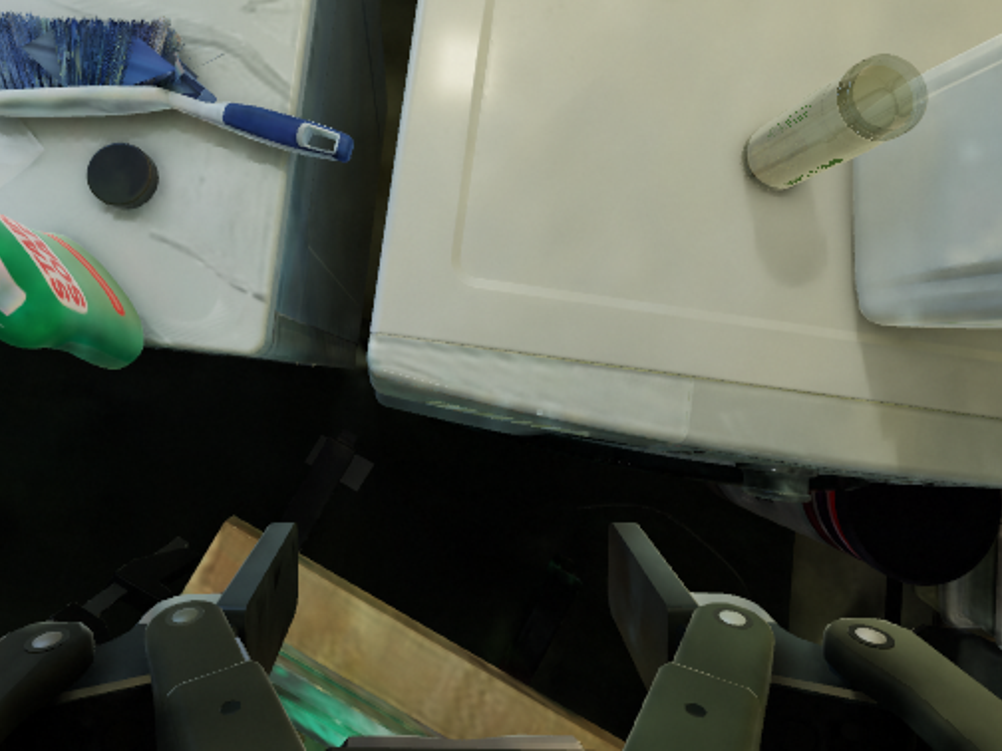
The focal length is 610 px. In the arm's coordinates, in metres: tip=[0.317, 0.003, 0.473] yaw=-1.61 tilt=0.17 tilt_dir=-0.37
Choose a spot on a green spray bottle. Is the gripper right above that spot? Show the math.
Green spray bottle: pixel (20, 275)
Spot straight below the gripper: (418, 409)
Gap right in the picture ≈ -0.232 m
Gap up in the picture ≈ 0.096 m
Picture right, in the arm's axes = (cos(yaw), sin(yaw)) = (cos(-1.61), sin(-1.61)) = (-0.039, -0.999)
Picture up, in the arm's axes = (-sin(yaw), cos(yaw)) = (0.999, -0.039)
Move = gap right × picture right + gap up × picture up = -0.232 × (-0.039, -0.999) + 0.096 × (0.999, -0.039) = (0.105, 0.228) m
New position = tip + move = (0.317, 0.003) + (0.105, 0.228) = (0.422, 0.231) m
Distance to move = √(0.105² + 0.228²) = 0.251 m
Lined up (within 0.02 m)? 0.251 ≥ 0.02, so no
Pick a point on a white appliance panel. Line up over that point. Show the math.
White appliance panel: pixel (607, 406)
Spot straight below the gripper: (418, 409)
Gap right in the picture ≈ 0.124 m
Gap up in the picture ≈ 0.016 m
Picture right, in the arm's axes = (cos(yaw), sin(yaw)) = (cos(-1.61), sin(-1.61)) = (-0.039, -0.999)
Picture up, in the arm's axes = (-sin(yaw), cos(yaw)) = (0.999, -0.039)
Move = gap right × picture right + gap up × picture up = 0.124 × (-0.039, -0.999) + 0.016 × (0.999, -0.039) = (0.011, -0.124) m
New position = tip + move = (0.317, 0.003) + (0.011, -0.124) = (0.328, -0.121) m
Distance to move = √(0.011² + (-0.124)²) = 0.124 m
Lined up to begin with (within 0.02 m)? 0.124 ≥ 0.02, so no
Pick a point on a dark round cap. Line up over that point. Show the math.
Dark round cap: pixel (116, 181)
Spot straight below the gripper: (418, 409)
Gap right in the picture ≈ -0.240 m
Gap up in the picture ≈ 0.188 m
Picture right, in the arm's axes = (cos(yaw), sin(yaw)) = (cos(-1.61), sin(-1.61)) = (-0.039, -0.999)
Picture up, in the arm's axes = (-sin(yaw), cos(yaw)) = (0.999, -0.039)
Move = gap right × picture right + gap up × picture up = -0.240 × (-0.039, -0.999) + 0.188 × (0.999, -0.039) = (0.197, 0.232) m
New position = tip + move = (0.317, 0.003) + (0.197, 0.232) = (0.514, 0.235) m
Distance to move = √(0.197² + 0.232²) = 0.304 m
Lined up to begin with (within 0.02 m)? 0.304 ≥ 0.02, so no
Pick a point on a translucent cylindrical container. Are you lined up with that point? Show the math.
Translucent cylindrical container: pixel (855, 112)
Spot straight below the gripper: (418, 409)
Gap right in the picture ≈ 0.228 m
Gap up in the picture ≈ 0.179 m
Picture right, in the arm's axes = (cos(yaw), sin(yaw)) = (cos(-1.61), sin(-1.61)) = (-0.039, -0.999)
Picture up, in the arm's axes = (-sin(yaw), cos(yaw)) = (0.999, -0.039)
Move = gap right × picture right + gap up × picture up = 0.228 × (-0.039, -0.999) + 0.179 × (0.999, -0.039) = (0.170, -0.235) m
New position = tip + move = (0.317, 0.003) + (0.170, -0.235) = (0.487, -0.232) m
Distance to move = √(0.170² + (-0.235)²) = 0.290 m
Lined up (within 0.02 m)? 0.290 ≥ 0.02, so no
